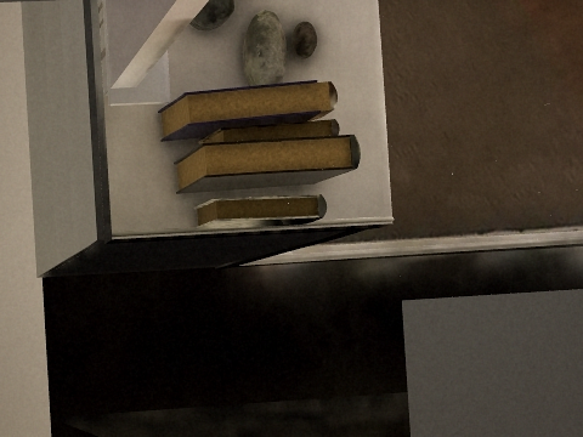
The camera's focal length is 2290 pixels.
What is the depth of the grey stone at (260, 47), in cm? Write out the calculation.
Real size ≈ 4.6 cm
Edge pixels: (242, 47), (286, 47)
Size in the image = 286 - 242 = 44 px
Depth = focal length × real size / size in the image = 2290 × 4.6 / 44 = 239.4 cm
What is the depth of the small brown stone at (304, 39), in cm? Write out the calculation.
Real size ≈ 3.9 cm
Edge pixels: (304, 21), (304, 59)
Size in the image = 59 - 21 = 38 px
Depth = focal length × real size / size in the image = 2290 × 3.9 / 38 = 235.0 cm
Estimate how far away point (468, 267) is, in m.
3.682
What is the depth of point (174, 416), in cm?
318.5
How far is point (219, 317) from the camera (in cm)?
359.4
